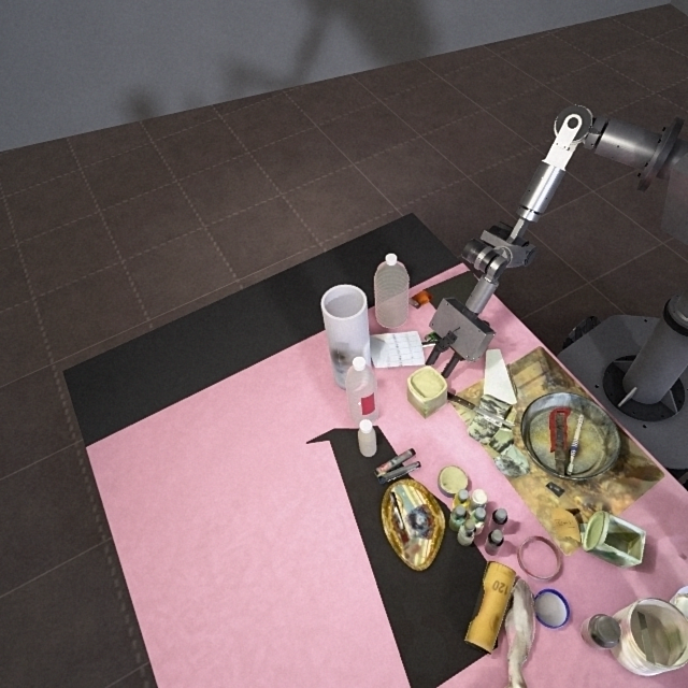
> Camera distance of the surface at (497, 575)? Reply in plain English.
Close to 43.3 in.
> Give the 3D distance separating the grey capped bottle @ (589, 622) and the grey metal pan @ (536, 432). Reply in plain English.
About 16.7 in, straight-line.
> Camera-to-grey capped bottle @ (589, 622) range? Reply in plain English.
That's 40.7 in.
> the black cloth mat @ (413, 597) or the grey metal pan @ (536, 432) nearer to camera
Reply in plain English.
The black cloth mat is in front.
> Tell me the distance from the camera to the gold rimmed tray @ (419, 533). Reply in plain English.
That's 47.7 in.
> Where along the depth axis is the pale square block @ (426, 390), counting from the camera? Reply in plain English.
52.4 in, roughly.
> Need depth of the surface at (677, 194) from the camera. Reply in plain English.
Roughly 47.0 in.
